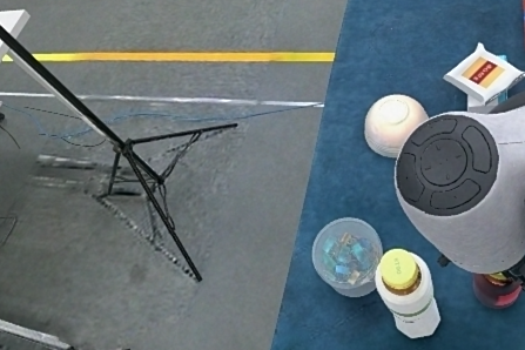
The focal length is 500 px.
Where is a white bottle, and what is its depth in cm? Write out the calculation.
Position in the image: (412, 301)
Endpoints: (386, 305), (433, 289)
Apparent size = √((433 − 386)² + (305 − 289)²) = 50 px
True size ≈ 5.6 cm
Distance = focal length × true size / apparent size = 500 × 5.6 / 50 = 56.0 cm
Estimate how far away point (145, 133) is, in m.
2.05
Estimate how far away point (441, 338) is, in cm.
69.1
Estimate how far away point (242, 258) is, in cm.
162.9
